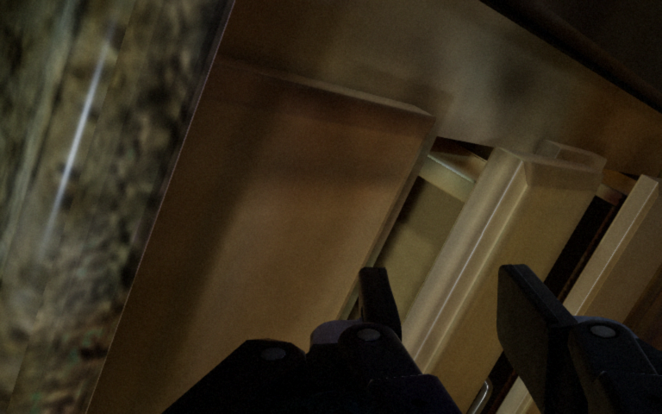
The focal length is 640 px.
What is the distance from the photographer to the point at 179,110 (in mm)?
136

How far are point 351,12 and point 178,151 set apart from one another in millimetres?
119

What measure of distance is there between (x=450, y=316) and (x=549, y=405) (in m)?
0.17

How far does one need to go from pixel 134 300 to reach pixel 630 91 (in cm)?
60.0

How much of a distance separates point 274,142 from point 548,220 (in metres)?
0.18

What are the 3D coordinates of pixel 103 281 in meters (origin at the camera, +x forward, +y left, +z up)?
(0.146, 0.052, -0.017)

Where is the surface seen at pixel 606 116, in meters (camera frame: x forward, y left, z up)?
(0.519, -0.224, 0.073)

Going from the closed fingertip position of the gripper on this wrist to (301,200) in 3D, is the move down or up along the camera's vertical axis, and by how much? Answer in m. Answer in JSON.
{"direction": "up", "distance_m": 0.027}

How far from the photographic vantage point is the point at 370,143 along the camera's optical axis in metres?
0.26

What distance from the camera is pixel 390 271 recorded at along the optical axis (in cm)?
44.3

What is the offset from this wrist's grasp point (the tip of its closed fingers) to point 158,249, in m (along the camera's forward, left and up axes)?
(0.031, 0.083, 0.011)

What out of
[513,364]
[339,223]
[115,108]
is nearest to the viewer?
[115,108]

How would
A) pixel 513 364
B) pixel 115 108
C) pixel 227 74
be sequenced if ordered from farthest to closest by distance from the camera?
1. pixel 227 74
2. pixel 513 364
3. pixel 115 108

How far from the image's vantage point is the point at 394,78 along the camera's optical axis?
0.915ft

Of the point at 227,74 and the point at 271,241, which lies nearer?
the point at 227,74

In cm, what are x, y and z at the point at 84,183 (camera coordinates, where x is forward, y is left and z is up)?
(13.0, 5.0, 0.5)

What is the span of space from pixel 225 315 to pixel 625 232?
0.42 meters

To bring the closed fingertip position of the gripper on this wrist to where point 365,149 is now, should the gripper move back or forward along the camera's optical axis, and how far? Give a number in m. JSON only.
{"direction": "forward", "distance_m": 0.086}

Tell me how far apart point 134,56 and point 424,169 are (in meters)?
0.23

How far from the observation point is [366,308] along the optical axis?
141mm

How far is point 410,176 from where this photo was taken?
1.099ft

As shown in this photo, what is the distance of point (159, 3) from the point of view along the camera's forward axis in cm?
12.0

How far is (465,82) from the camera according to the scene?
0.33 meters

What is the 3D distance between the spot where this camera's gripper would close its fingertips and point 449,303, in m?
0.14

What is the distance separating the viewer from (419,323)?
12.09 inches

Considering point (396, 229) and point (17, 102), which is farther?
point (396, 229)

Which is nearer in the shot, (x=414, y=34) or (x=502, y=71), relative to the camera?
(x=414, y=34)
